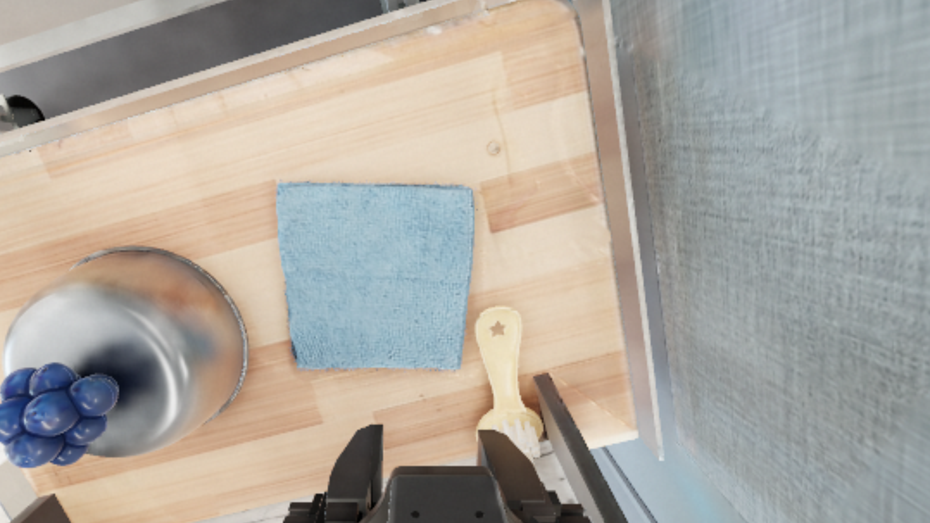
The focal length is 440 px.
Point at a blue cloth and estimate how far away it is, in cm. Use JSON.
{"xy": [351, 258], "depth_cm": 24.1}
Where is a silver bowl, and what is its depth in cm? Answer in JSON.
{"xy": [164, 337], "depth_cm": 21.0}
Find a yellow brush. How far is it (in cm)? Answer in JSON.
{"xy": [496, 363], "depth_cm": 26.4}
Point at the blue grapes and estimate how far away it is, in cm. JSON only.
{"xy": [59, 408], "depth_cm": 17.7}
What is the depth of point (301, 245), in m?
0.238
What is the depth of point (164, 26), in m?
0.680
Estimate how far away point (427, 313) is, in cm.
25.0
